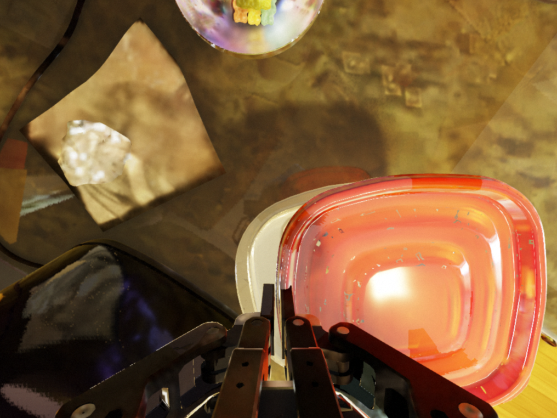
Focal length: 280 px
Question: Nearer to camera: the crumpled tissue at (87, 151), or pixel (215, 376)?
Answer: Pixel (215, 376) is nearer.

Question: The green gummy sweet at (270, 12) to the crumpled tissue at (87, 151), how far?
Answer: It comes to 208 millimeters.

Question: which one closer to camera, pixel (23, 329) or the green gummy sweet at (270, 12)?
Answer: Pixel (23, 329) is the nearer one.

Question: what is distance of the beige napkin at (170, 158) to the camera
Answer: Depth: 283 millimeters.

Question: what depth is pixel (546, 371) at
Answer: The depth is 1364 millimeters.

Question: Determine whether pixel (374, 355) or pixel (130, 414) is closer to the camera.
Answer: That's pixel (130, 414).

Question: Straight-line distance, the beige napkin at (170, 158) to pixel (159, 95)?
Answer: approx 62 millimeters

